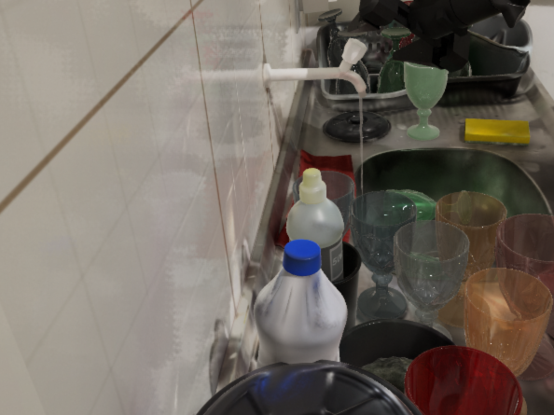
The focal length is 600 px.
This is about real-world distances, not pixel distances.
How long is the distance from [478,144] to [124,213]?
0.925 metres

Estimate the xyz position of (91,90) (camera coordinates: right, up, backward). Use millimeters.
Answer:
(-104, 65, -332)

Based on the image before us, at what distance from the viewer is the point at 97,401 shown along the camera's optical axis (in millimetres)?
344

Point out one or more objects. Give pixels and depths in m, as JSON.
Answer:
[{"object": "white bottle", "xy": [282, 311], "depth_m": 0.470}, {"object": "white tap knob", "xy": [359, 49], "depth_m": 0.861}, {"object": "clear goblet", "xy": [446, 250], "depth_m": 0.684}, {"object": "pink goblet", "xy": [545, 250], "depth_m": 0.653}, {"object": "amber goblet", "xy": [513, 302], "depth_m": 0.606}]

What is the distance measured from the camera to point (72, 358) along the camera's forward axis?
31.3 cm

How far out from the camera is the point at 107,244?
355mm

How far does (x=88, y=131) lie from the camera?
12.93 inches

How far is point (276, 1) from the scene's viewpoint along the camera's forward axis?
1030 mm

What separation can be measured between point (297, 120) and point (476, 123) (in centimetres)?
35.7

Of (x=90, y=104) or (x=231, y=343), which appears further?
(x=231, y=343)

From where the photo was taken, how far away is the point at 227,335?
0.667 m

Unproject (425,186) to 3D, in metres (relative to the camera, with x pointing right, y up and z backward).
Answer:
(0.297, 0.043, -1.189)

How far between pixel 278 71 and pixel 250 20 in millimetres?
121

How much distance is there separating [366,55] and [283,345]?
46.97 inches

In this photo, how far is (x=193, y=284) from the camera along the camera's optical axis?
1.754 feet

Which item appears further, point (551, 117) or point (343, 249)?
point (551, 117)

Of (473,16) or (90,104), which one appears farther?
(473,16)

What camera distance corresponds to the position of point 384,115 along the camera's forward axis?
4.286ft
